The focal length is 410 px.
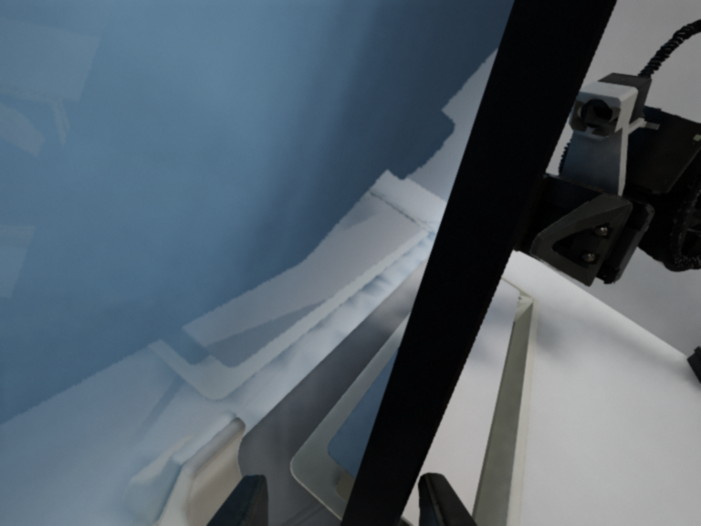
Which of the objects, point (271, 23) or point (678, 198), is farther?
point (678, 198)

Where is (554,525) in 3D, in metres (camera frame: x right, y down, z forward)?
(0.135, 0.174, 0.269)

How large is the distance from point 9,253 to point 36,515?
0.068 m

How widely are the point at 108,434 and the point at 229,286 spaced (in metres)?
0.039

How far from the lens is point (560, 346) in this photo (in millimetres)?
504

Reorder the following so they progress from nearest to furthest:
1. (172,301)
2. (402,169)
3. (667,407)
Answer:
1. (172,301)
2. (402,169)
3. (667,407)

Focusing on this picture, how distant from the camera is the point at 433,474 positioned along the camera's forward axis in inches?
3.49

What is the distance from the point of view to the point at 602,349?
560 millimetres

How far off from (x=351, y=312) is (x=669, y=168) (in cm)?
29.8

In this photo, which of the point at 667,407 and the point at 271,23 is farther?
the point at 667,407

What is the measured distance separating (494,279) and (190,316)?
6.0 cm

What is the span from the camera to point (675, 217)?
371mm

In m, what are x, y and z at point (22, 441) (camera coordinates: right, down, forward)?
(-0.051, 0.028, 0.063)

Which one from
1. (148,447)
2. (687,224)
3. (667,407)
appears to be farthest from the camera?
(667,407)

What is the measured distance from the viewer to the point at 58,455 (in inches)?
2.91

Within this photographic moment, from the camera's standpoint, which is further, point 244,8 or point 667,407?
point 667,407

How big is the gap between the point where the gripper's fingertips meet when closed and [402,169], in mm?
111

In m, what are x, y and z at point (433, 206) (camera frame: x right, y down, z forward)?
(0.058, -0.039, 0.285)

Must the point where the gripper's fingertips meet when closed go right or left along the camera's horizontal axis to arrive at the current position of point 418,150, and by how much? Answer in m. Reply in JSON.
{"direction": "right", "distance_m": 0.028}

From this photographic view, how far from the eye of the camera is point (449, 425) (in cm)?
29.5

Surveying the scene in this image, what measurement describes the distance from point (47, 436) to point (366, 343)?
0.277 metres

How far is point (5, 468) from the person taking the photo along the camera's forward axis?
0.208 feet

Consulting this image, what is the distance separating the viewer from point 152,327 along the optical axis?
7.5cm

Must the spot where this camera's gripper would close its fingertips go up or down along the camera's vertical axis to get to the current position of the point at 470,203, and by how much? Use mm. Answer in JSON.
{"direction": "up", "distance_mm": 61}

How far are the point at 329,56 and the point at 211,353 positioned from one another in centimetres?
7.7

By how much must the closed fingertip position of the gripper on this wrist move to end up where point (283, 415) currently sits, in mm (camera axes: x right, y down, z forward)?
(-39, 40, 151)

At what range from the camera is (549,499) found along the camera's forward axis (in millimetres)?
286
